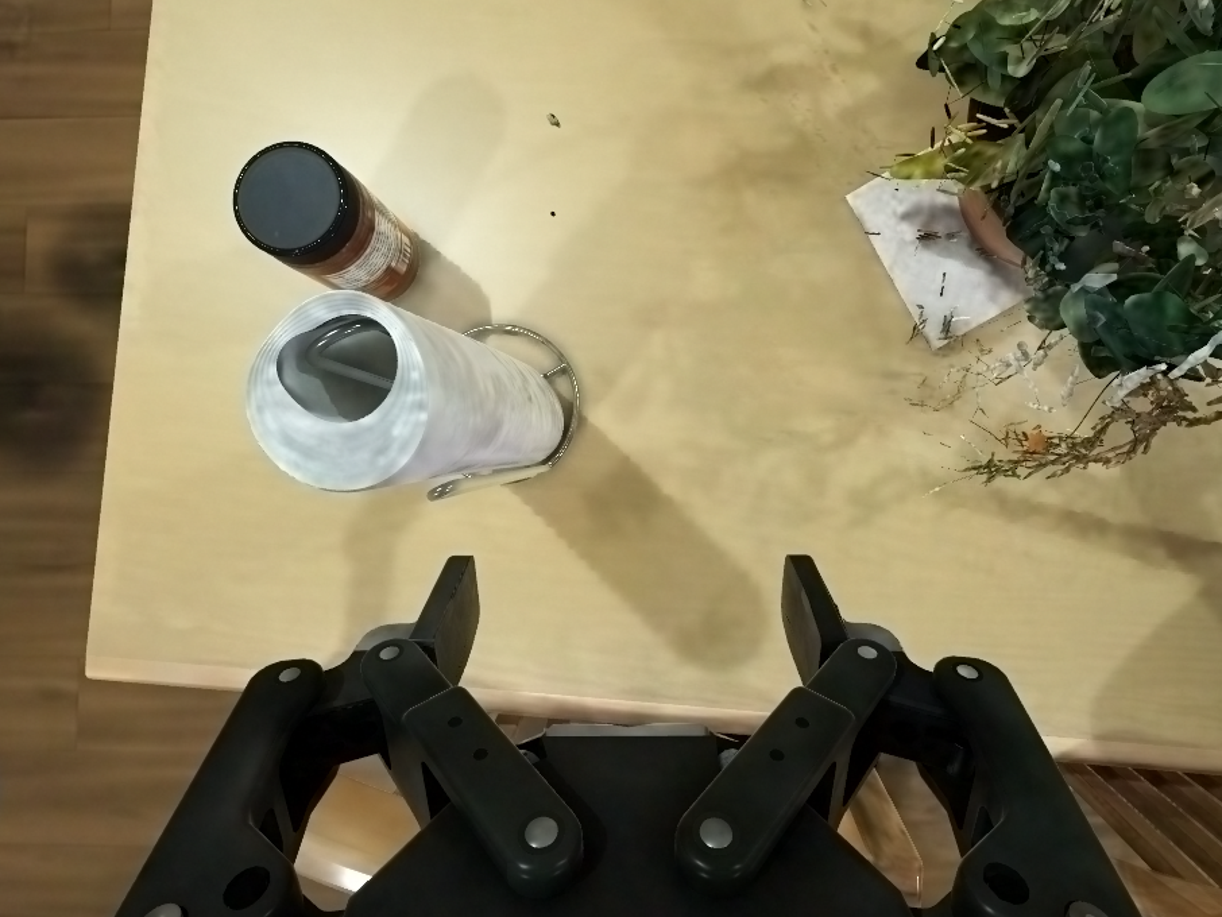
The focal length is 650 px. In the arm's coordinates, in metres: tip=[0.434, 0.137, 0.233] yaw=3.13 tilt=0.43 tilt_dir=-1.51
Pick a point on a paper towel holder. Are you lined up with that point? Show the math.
Paper towel holder: pixel (463, 484)
Going straight down, the gripper lands at: (647, 499)
Error right in the picture ≈ -0.078 m
Error up in the picture ≈ 0.019 m
Picture right, in the arm's axes = (cos(yaw), sin(yaw)) = (cos(3.13), sin(3.13)) = (-1.000, 0.012)
Picture up, in the arm's axes = (-sin(yaw), cos(yaw)) = (-0.012, -1.000)
Move = error right × picture right + error up × picture up = -0.078 × (-1.000, 0.012) + 0.019 × (-0.012, -1.000) = (0.078, -0.020) m
Goal = tip + move = (0.434, 0.137) + (0.078, -0.020) = (0.512, 0.117) m
Length of the move = √(0.078² + (-0.020)²) = 0.081 m
Lined up (within 0.02 m)? 0.081 ≥ 0.02, so no
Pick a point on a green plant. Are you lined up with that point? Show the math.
Green plant: pixel (1091, 104)
Going straight down, the gripper lands at: (647, 499)
Error right in the picture ≈ 0.216 m
Error up in the picture ≈ 0.201 m
Picture right, in the arm's axes = (cos(yaw), sin(yaw)) = (cos(3.13), sin(3.13)) = (-1.000, 0.012)
Picture up, in the arm's axes = (-sin(yaw), cos(yaw)) = (-0.012, -1.000)
Move = error right × picture right + error up × picture up = 0.216 × (-1.000, 0.012) + 0.201 × (-0.012, -1.000) = (-0.218, -0.198) m
Goal = tip + move = (0.434, 0.137) + (-0.218, -0.198) = (0.216, -0.061) m
Length of the move = √((-0.218)² + (-0.198)²) = 0.294 m
Lined up (within 0.02 m)? 0.294 ≥ 0.02, so no
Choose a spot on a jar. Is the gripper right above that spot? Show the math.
Jar: pixel (386, 256)
Going straight down, the gripper lands at: (647, 499)
Error right in the picture ≈ -0.187 m
Error up in the picture ≈ 0.177 m
Picture right, in the arm's axes = (cos(yaw), sin(yaw)) = (cos(3.13), sin(3.13)) = (-1.000, 0.012)
Picture up, in the arm's axes = (-sin(yaw), cos(yaw)) = (-0.012, -1.000)
Move = error right × picture right + error up × picture up = -0.187 × (-1.000, 0.012) + 0.177 × (-0.012, -1.000) = (0.185, -0.179) m
Goal = tip + move = (0.434, 0.137) + (0.185, -0.179) = (0.619, -0.042) m
Length of the move = √(0.185² + (-0.179)²) = 0.257 m
Lined up (within 0.02 m)? 0.257 ≥ 0.02, so no
